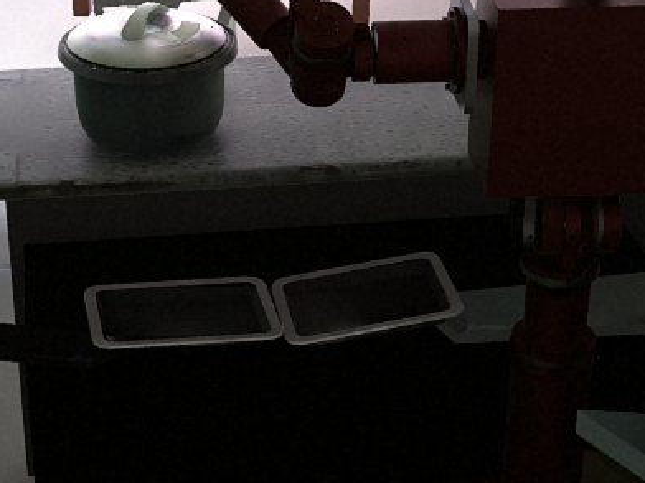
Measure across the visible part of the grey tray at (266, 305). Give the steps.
True size ~ 33.7 cm
Edges: (87, 317), (273, 306)
Size in pixels = sqrt((273 - 87)**2 + (317 - 306)**2) = 186 px
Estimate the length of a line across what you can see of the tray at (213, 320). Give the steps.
True size ~ 29.5 cm
Edges: (102, 316), (263, 307)
Size in pixels = sqrt((263 - 102)**2 + (316 - 307)**2) = 161 px
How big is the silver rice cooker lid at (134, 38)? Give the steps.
True size ~ 28.1 cm
Edges: (62, 44), (225, 31)
Size in pixels = sqrt((225 - 62)**2 + (44 - 31)**2) = 164 px
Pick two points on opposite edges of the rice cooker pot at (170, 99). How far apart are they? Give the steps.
True size ~ 25.8 cm
Edges: (74, 91), (224, 83)
Size in pixels = sqrt((224 - 74)**2 + (91 - 83)**2) = 150 px
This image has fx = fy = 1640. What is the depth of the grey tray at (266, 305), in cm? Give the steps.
Depth = focal length * true size / size in pixels = 1640 * 33.7 / 186 = 297.1 cm
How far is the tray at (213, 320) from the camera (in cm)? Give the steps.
Depth = focal length * true size / size in pixels = 1640 * 29.5 / 161 = 300.5 cm
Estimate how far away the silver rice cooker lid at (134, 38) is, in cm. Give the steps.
Depth = focal length * true size / size in pixels = 1640 * 28.1 / 164 = 281.0 cm
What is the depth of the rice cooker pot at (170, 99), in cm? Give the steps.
Depth = focal length * true size / size in pixels = 1640 * 25.8 / 150 = 282.1 cm
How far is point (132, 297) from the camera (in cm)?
303.9
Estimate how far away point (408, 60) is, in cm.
238.5
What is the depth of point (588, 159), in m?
2.426
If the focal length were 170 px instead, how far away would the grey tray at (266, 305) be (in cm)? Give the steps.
Depth = focal length * true size / size in pixels = 170 * 33.7 / 186 = 30.8 cm
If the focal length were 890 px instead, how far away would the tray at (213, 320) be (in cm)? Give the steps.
Depth = focal length * true size / size in pixels = 890 * 29.5 / 161 = 163.1 cm
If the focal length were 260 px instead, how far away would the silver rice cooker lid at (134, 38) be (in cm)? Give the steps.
Depth = focal length * true size / size in pixels = 260 * 28.1 / 164 = 44.5 cm
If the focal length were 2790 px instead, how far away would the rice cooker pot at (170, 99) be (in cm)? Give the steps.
Depth = focal length * true size / size in pixels = 2790 * 25.8 / 150 = 479.9 cm
